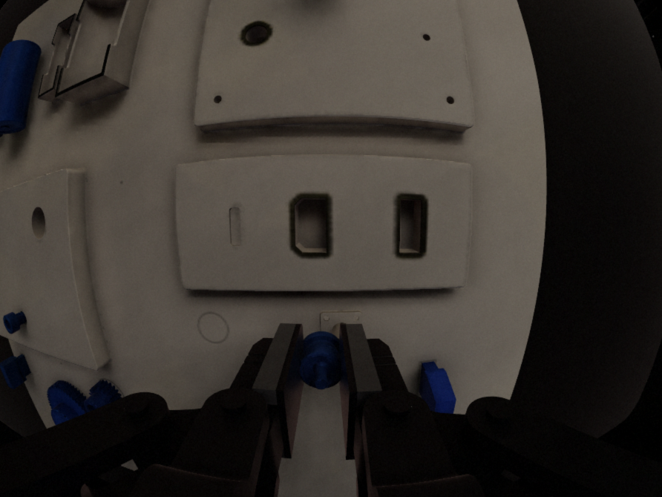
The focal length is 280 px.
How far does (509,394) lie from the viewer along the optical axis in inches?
4.95

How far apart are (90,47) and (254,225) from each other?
0.145 m

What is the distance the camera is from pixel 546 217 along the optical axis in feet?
0.385

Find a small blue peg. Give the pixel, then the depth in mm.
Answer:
(323, 353), 77 mm

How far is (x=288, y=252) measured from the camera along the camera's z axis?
0.103m

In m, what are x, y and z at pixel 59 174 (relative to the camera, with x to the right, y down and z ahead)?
(-0.132, -0.038, 0.091)

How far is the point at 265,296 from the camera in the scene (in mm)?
115

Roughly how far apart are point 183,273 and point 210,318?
0.025m

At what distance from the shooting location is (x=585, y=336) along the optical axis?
0.129m

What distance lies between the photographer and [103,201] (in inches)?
4.21

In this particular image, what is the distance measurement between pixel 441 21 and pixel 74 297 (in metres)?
0.214

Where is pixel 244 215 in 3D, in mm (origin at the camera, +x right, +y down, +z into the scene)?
(-32, -12, 101)

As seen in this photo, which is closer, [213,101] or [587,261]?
[213,101]

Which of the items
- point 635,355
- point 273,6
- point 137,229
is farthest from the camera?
point 635,355

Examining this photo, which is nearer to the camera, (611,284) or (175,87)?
(175,87)

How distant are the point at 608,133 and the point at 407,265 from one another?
170 millimetres

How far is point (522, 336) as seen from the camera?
0.120 m

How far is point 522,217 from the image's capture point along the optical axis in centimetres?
11.1
